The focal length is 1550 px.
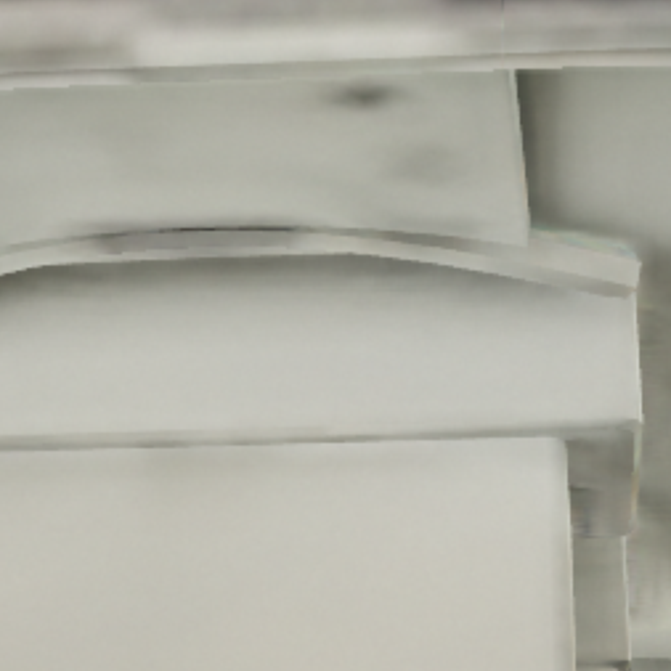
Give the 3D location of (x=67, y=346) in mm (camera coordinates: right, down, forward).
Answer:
(-14, 1, 82)

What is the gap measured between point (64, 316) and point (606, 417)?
0.094 ft

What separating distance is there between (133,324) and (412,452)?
16mm

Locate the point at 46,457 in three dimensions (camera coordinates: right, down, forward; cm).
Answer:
(-1.5, 0.6, 8.1)

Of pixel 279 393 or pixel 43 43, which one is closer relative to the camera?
pixel 43 43

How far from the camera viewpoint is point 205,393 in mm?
79

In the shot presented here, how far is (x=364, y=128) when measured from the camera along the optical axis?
0.064 meters

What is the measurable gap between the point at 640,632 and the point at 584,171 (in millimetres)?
90

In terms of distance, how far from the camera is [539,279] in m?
0.077

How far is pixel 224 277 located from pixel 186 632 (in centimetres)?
1.8

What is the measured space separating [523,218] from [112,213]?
0.019 metres

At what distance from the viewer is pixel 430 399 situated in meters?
0.077

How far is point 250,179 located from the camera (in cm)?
7.0

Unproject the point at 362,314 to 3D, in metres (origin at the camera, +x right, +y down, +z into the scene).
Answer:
(0.001, -0.001, 0.080)

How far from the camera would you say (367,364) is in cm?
7.9

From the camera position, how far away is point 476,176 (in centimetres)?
6.8

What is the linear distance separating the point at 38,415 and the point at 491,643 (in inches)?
1.01

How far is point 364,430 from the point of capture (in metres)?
0.077

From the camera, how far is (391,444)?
78mm
